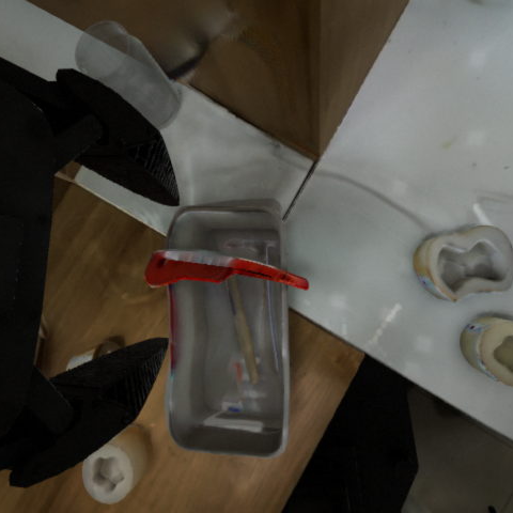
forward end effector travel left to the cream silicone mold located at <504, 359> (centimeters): 11
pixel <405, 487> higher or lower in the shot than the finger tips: lower
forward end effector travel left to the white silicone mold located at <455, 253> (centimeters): 12
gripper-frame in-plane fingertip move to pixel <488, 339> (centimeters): right by 28; down by 7
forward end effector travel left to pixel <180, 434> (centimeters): 9
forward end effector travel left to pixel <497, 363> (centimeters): 10
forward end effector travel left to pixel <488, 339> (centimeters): 10
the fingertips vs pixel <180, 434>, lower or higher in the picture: higher
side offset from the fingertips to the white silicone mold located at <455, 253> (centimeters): right by 26
